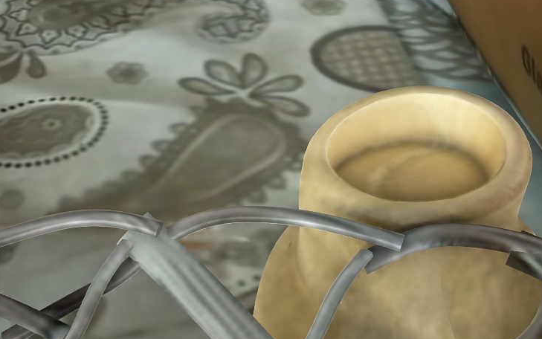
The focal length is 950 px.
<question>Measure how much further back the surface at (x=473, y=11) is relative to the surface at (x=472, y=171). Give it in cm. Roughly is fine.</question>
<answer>15</answer>
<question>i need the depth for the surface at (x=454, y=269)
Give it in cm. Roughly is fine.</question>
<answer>21</answer>
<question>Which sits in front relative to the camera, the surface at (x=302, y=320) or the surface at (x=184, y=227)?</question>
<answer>surface at (x=184, y=227)</answer>
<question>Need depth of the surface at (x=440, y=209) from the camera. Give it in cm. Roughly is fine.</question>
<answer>20</answer>
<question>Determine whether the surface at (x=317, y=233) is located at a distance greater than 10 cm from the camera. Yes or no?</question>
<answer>Yes.</answer>
